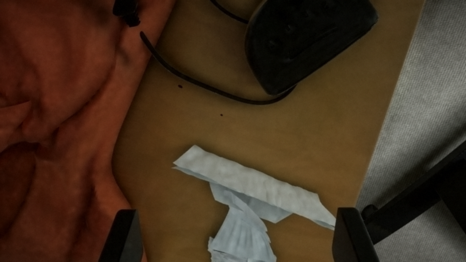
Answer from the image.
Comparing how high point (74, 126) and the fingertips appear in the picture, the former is higher.
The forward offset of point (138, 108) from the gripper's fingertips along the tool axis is 21.7 centimetres.
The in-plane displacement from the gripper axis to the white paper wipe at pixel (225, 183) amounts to 0.7 centimetres left and 9.9 centimetres down.
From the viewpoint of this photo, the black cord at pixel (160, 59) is 33.4 centimetres away.
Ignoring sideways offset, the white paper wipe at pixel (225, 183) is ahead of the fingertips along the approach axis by 15.9 centimetres.
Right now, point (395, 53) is 24.0 centimetres from the gripper tips.
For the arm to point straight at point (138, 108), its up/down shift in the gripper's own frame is 5.8 centimetres down.
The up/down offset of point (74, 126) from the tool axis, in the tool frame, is 4.8 centimetres down.
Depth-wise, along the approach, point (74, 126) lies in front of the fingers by 16.5 centimetres.
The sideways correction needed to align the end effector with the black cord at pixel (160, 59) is 6.1 centimetres left.
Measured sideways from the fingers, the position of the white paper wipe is 0.7 centimetres left.
